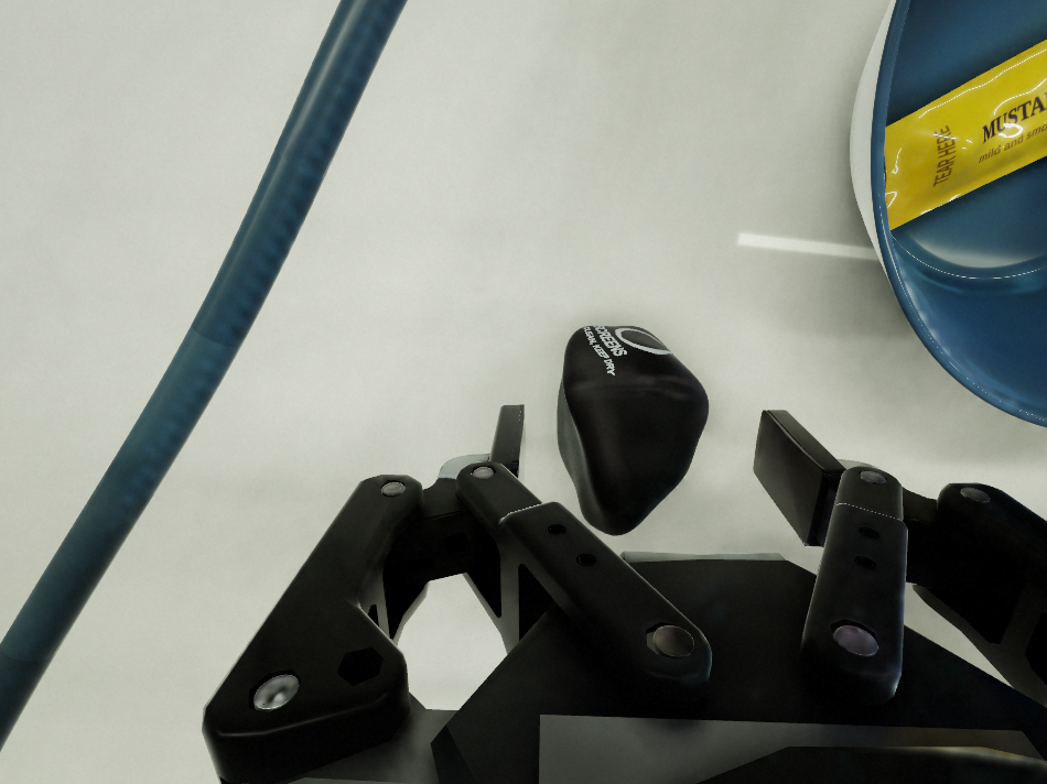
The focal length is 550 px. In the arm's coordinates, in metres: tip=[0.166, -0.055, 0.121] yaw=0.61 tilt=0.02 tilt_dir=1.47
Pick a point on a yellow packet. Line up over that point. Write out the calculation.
Yellow packet: at (1042, 116)
Going straight down, the gripper lands at: (620, 377)
Offset right in the picture ≈ 0.122 m
Offset up in the picture ≈ 0.093 m
Picture right, in the arm's axes = (cos(yaw), sin(yaw)) = (cos(0.61), sin(0.61)) = (0.820, 0.573)
Picture up, in the arm's axes = (-sin(yaw), cos(yaw)) = (-0.573, 0.820)
Move = offset right · picture right + offset up · picture up = 0.122 · (0.820, 0.573) + 0.093 · (-0.573, 0.820) = (0.047, 0.146) m
New position = tip + move = (0.166, -0.055) + (0.047, 0.146) = (0.213, 0.091) m
Length of the move = √(0.047² + 0.146²) = 0.153 m
Lined up before the move (within 0.02 m)? 0.153 ≥ 0.02, so no
